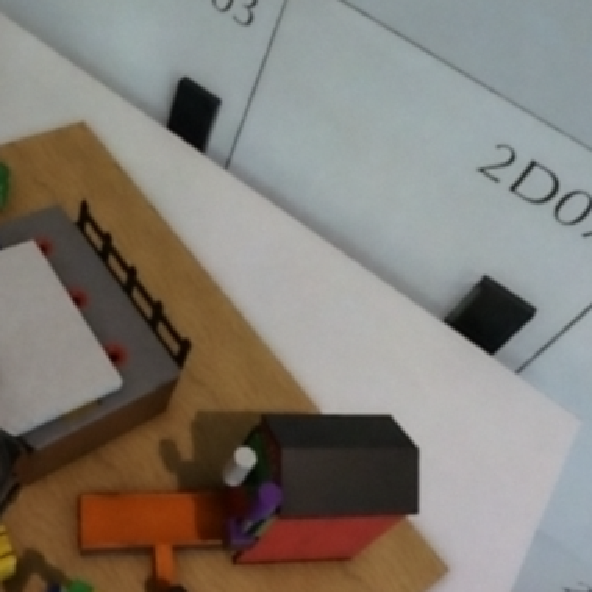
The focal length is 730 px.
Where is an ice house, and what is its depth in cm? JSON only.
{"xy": [349, 453], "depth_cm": 46.0}
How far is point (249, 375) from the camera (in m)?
0.634
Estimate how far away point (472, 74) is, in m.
0.608
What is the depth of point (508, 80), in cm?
59.3
